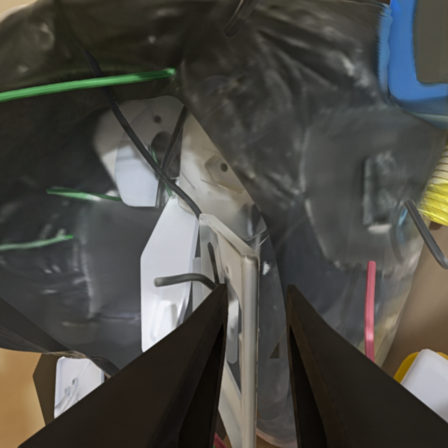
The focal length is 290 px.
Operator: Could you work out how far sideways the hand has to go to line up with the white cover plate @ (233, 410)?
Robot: Left: 1.3 centimetres.
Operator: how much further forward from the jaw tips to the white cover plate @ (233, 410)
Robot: 0.5 centimetres.
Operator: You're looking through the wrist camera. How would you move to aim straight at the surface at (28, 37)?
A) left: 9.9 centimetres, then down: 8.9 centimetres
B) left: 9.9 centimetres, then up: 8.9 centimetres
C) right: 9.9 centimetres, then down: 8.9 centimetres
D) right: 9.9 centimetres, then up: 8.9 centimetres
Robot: B) left: 9.9 centimetres, then up: 8.9 centimetres
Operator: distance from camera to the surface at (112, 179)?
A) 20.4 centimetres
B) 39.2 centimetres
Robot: A) 20.4 centimetres
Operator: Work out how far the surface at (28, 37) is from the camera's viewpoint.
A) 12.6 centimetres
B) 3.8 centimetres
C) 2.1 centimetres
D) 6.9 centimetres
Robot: A) 12.6 centimetres
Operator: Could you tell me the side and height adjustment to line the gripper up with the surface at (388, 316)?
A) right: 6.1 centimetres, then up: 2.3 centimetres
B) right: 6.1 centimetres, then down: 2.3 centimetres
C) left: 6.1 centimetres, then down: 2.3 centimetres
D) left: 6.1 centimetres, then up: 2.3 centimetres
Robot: B) right: 6.1 centimetres, then down: 2.3 centimetres
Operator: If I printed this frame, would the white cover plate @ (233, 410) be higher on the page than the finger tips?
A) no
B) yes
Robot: A) no
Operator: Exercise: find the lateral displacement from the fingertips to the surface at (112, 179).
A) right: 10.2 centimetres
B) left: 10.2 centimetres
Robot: B) left: 10.2 centimetres
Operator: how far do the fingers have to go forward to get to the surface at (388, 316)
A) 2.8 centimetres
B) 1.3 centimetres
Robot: B) 1.3 centimetres
